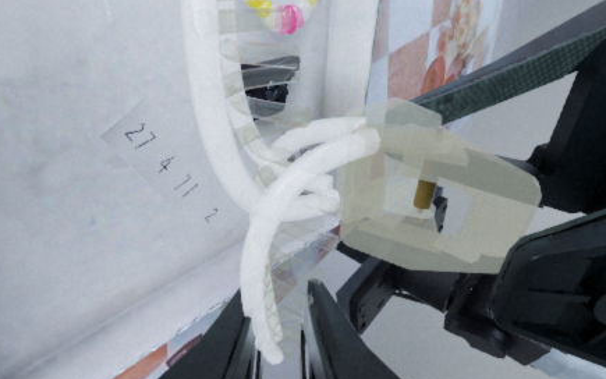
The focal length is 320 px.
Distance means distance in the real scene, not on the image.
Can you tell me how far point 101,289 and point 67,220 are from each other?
0.124 ft

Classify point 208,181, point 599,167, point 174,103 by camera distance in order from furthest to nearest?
1. point 208,181
2. point 174,103
3. point 599,167

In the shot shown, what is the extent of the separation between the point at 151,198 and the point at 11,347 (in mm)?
75

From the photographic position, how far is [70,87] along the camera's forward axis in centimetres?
10.2

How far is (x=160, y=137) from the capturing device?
0.133 meters

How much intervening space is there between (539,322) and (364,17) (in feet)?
0.553

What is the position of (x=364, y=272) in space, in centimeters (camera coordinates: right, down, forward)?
(6.3, 8.8, 34.3)

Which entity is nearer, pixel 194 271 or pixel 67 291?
pixel 67 291

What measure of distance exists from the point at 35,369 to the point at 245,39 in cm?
16.7

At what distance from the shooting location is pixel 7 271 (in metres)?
0.106

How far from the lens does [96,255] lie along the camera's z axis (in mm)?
129

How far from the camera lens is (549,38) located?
97 millimetres

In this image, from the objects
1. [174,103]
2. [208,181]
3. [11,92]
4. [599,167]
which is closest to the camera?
[11,92]

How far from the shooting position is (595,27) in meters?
0.091

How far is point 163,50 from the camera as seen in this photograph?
0.400 feet

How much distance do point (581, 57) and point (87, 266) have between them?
180mm

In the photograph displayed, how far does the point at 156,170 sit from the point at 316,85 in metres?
0.110

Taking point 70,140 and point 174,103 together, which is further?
point 174,103

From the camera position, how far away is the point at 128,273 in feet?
0.471

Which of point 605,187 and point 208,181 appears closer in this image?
point 605,187

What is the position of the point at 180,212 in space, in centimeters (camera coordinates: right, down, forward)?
(-6.1, 1.1, 15.4)

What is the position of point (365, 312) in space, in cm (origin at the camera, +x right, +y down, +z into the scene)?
(6.6, 13.3, 34.9)

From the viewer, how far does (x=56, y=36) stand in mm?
96
